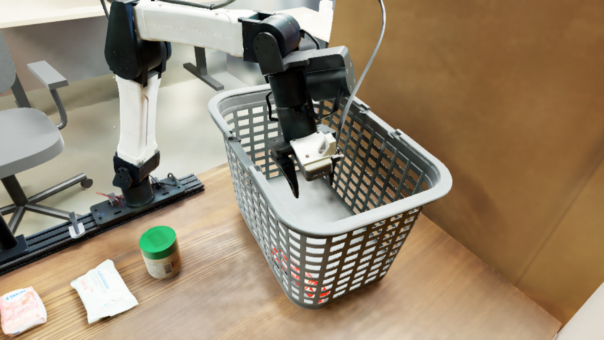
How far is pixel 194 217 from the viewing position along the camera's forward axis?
85.0cm

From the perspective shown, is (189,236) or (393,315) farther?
(189,236)

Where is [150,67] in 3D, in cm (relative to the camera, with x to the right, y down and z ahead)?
(-25.5, -17.2, 61.0)

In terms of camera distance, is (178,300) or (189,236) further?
(189,236)

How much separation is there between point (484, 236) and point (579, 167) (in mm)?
241

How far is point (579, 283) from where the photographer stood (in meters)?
0.648

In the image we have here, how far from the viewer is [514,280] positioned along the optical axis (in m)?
0.749

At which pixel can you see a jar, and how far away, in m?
(156, 265), 0.682 m

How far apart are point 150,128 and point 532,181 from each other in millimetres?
730

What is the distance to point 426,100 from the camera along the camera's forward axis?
817mm

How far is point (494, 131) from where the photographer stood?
706mm

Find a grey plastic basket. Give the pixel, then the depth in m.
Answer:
(342,244), 0.779 m

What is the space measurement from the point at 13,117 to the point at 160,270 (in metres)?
1.448

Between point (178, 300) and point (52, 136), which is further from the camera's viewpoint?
point (52, 136)

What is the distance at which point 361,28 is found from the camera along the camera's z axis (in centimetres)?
92.2

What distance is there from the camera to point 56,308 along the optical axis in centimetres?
65.3

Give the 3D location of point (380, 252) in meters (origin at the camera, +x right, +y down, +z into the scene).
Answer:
(0.166, 0.173, 0.762)

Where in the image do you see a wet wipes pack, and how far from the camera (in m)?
(110, 288), 0.662 m

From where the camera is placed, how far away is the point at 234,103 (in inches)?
29.98

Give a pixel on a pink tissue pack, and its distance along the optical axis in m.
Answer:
[26,305], 0.626 m

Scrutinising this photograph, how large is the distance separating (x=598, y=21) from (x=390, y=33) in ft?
1.331
